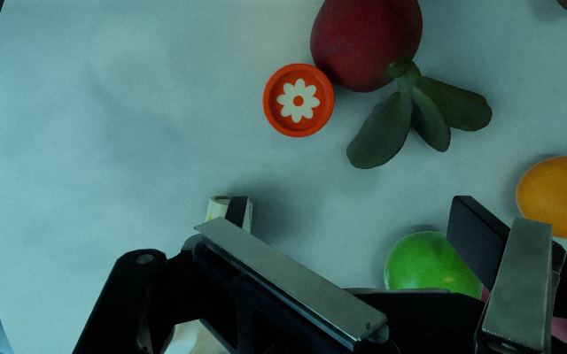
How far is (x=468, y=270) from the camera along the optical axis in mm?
296

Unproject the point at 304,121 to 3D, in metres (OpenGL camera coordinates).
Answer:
(0.015, 0.040, -0.274)

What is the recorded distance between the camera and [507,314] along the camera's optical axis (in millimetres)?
74

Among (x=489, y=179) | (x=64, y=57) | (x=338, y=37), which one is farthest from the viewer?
(x=489, y=179)

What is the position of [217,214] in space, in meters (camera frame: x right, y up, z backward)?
(-0.054, -0.031, -0.308)

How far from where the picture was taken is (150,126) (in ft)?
1.049

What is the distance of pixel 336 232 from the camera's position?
0.362m

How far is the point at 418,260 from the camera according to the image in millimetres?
306

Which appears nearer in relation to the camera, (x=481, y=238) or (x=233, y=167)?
(x=481, y=238)

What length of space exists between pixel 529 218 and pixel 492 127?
8.5 centimetres

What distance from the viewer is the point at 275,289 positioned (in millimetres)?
85

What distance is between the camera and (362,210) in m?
0.357

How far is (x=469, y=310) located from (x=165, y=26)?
0.290m

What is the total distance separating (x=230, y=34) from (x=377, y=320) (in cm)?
27.6

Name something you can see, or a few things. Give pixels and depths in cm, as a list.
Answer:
- red radish [360,63]: 25.4 cm

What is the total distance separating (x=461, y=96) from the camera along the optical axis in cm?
31.3

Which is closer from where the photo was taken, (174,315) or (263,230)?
(174,315)

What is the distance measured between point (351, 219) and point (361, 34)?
176 mm
